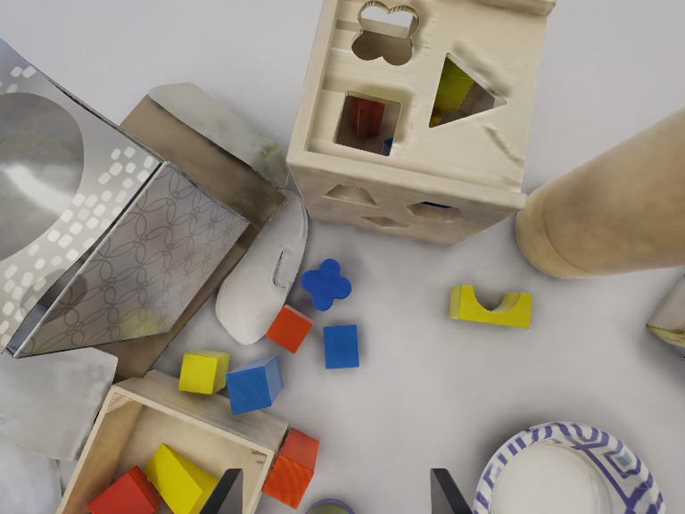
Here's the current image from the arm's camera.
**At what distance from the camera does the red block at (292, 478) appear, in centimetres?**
26.3 centimetres

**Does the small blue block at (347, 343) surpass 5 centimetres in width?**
no

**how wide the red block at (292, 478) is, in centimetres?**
2.9 centimetres

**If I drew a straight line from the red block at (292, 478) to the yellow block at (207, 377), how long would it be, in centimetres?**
10.4 centimetres

